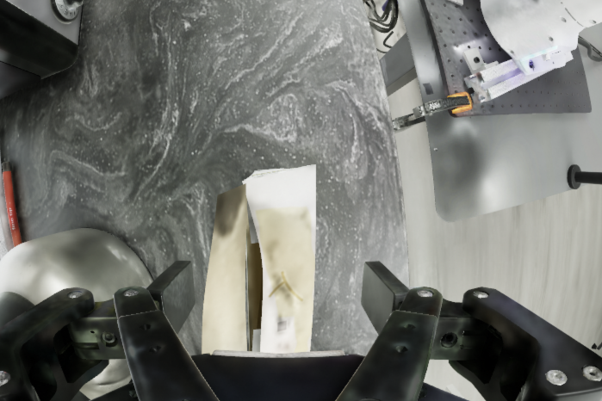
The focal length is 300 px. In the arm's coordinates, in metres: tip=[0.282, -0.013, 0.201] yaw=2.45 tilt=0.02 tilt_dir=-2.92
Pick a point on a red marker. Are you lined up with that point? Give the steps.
Red marker: pixel (9, 202)
Where the gripper would land: (275, 223)
Offset right in the image: about -0.329 m
Offset up in the image: about 0.020 m
Image right, in the arm's axes = (cos(yaw), sin(yaw)) = (cos(2.45), sin(2.45)) = (-0.770, 0.638)
Image up, in the arm's axes = (-sin(yaw), cos(yaw)) = (-0.638, -0.770)
Move = offset right * image right + offset up * image up = -0.329 * (-0.770, 0.638) + 0.020 * (-0.638, -0.770) = (0.241, -0.225) m
Target = tip + move = (0.282, -0.013) + (0.241, -0.225) = (0.523, -0.238) m
Distance to move = sqrt(0.241^2 + (-0.225)^2) = 0.330 m
Lined up (within 0.02 m)? 0.330 >= 0.02, so no
